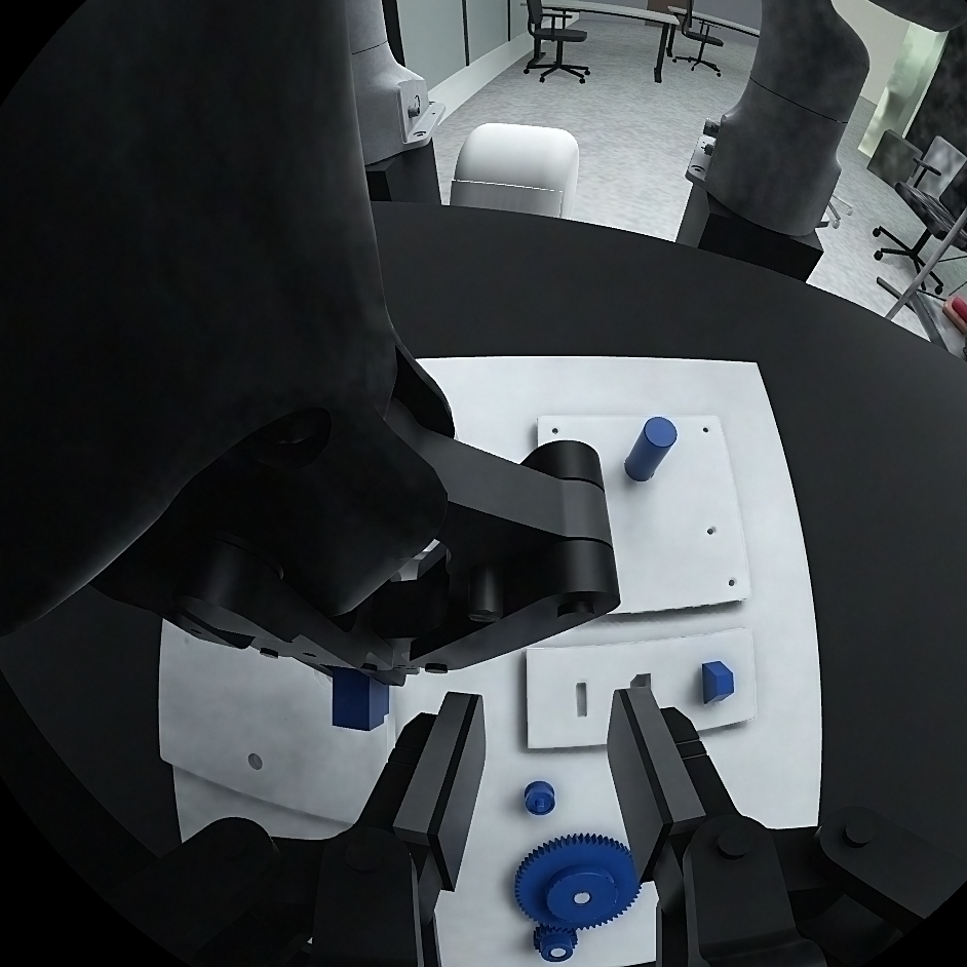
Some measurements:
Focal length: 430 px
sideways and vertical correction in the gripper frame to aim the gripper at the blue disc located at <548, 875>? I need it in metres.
Shift 0.007 m right and 0.151 m down.
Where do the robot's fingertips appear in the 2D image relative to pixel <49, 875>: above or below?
The robot's fingertips appear above pixel <49, 875> in the 2D image.
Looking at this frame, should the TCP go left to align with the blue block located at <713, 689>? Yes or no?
No.
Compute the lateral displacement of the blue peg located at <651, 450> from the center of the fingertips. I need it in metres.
It comes to 0.053 m right.
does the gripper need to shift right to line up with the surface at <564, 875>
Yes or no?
Yes.
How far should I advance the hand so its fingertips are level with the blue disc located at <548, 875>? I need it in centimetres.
4.1 cm ahead.
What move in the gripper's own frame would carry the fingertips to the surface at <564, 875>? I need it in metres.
In the end effector's own frame, reaching the surface at <564, 875> takes a move of 0.013 m right, 0.144 m down and 0.037 m forward.
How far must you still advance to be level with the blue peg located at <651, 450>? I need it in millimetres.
Approx. 125 mm.
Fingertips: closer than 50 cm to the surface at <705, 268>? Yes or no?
Yes.
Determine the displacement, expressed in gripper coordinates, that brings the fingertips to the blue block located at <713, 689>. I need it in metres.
It's 0.083 m right, 0.063 m down and 0.084 m forward.
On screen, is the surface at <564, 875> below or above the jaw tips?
The surface at <564, 875> appears below the jaw tips in the photo.
